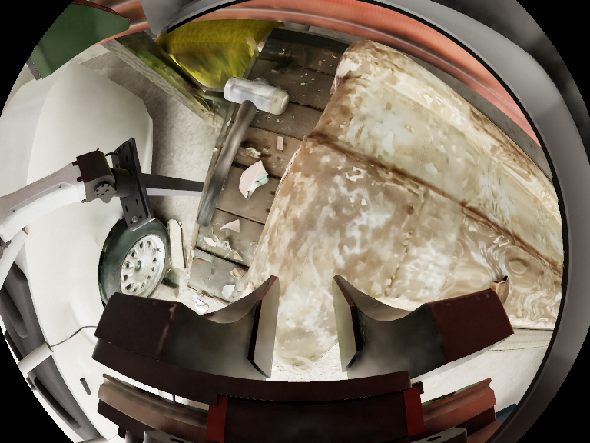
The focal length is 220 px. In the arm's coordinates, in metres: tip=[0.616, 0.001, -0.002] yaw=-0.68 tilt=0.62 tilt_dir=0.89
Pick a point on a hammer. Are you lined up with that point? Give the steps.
Hammer: at (260, 99)
Spot straight below the gripper: (304, 255)
Gap right in the image ≈ -0.069 m
Gap up in the image ≈ 0.233 m
Image right, in the arm's axes = (cos(yaw), sin(yaw)) = (cos(-0.68), sin(-0.68)) = (0.778, -0.629)
Image up, in the arm's axes = (-sin(yaw), cos(yaw)) = (0.629, 0.778)
Move = gap right * image right + gap up * image up = -0.069 * (0.778, -0.629) + 0.233 * (0.629, 0.778) = (0.093, 0.225) m
Target = tip + move = (0.616, 0.001) + (0.093, 0.225) = (0.709, 0.226) m
Distance to move = sqrt(0.093^2 + 0.225^2) = 0.243 m
Lined up (within 0.02 m)? 0.243 >= 0.02, so no
